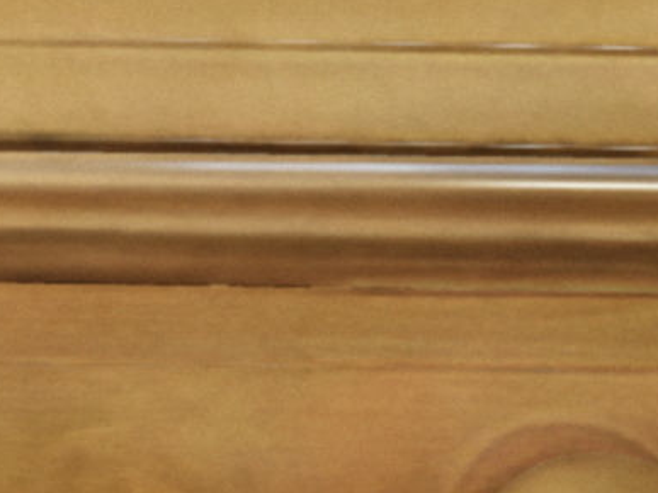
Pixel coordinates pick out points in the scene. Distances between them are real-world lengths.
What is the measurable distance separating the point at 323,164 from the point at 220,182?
22mm

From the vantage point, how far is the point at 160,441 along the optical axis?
0.854ft

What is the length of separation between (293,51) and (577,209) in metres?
0.079

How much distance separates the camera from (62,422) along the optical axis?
264 millimetres

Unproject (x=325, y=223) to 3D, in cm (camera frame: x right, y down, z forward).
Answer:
(-0.1, -0.5, 29.8)

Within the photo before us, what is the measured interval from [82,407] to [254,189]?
5.9 cm

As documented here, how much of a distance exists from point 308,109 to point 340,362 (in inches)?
2.75

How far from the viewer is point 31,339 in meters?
0.281

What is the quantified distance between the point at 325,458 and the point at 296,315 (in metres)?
0.039

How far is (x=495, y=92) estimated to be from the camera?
0.316m

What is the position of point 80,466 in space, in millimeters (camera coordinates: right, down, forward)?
(-46, 41, 257)

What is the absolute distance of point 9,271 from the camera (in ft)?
1.043

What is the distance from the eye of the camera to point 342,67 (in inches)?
12.63

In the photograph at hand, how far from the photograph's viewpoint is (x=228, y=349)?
0.277 meters

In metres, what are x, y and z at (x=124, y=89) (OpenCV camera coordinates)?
(-0.047, -0.036, 0.320)

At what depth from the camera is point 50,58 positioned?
12.80 inches

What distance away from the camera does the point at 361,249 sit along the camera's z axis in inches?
12.01

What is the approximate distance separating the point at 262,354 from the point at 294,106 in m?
0.068
